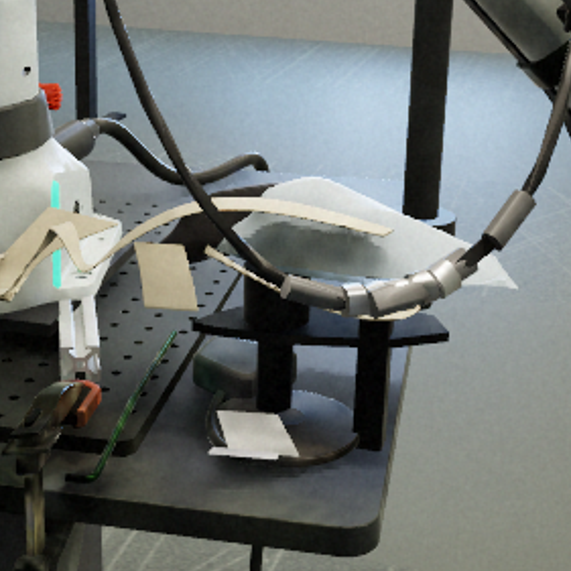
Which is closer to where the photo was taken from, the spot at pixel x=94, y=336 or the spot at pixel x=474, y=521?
The spot at pixel x=94, y=336.

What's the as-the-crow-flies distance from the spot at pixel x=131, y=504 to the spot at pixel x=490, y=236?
About 14 inches.

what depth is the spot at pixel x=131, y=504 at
About 27 inches.

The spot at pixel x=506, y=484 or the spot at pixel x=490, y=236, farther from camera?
The spot at pixel x=506, y=484.

